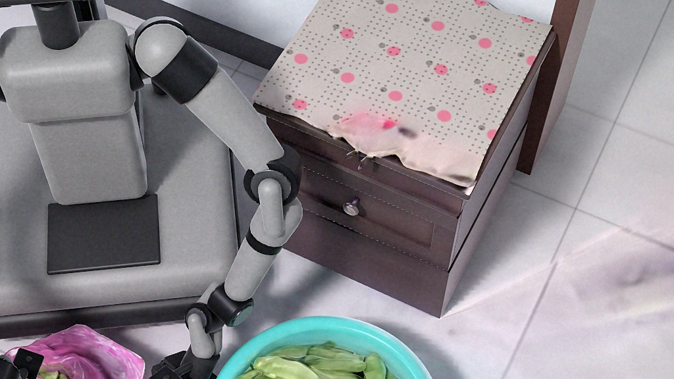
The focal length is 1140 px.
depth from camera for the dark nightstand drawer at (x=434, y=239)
6.5 feet
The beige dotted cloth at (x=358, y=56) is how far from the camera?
6.5 feet
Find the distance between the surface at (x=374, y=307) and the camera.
7.3 feet
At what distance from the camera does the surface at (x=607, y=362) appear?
7.1 feet
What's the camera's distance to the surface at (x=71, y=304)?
6.7 feet
